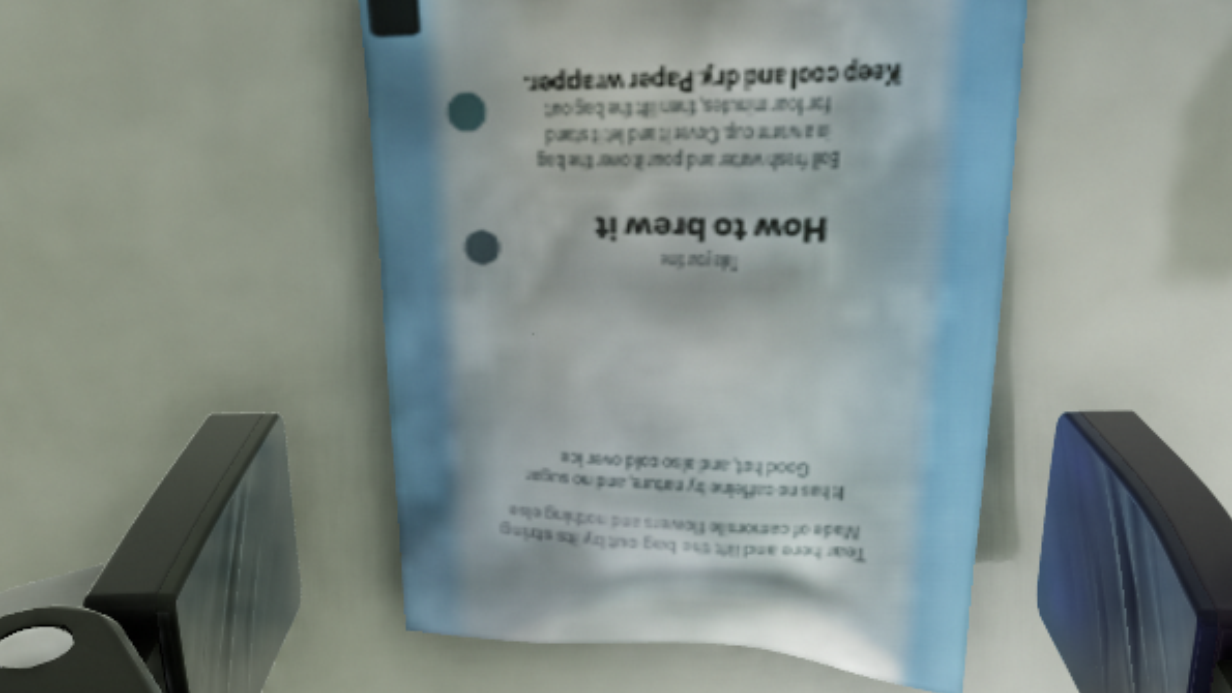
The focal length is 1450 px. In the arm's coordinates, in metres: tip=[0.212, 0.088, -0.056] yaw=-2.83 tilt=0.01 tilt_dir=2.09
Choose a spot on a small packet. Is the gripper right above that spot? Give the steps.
Small packet: at (622, 278)
Going straight down, the gripper lands at: (670, 434)
Offset right in the image ≈ -0.005 m
Offset up in the image ≈ 0.017 m
Image right, in the arm's axes = (cos(yaw), sin(yaw)) = (cos(-2.83), sin(-2.83)) = (-0.952, -0.307)
Image up, in the arm's axes = (-sin(yaw), cos(yaw)) = (0.307, -0.952)
Move = offset right × image right + offset up × image up = -0.005 × (-0.952, -0.307) + 0.017 × (0.307, -0.952) = (0.010, -0.015) m
Target = tip + move = (0.212, 0.088) + (0.010, -0.015) = (0.222, 0.073) m
Length of the move = √(0.010² + (-0.015)²) = 0.018 m
Lined up (within 0.02 m)? 0.018 < 0.02, so yes
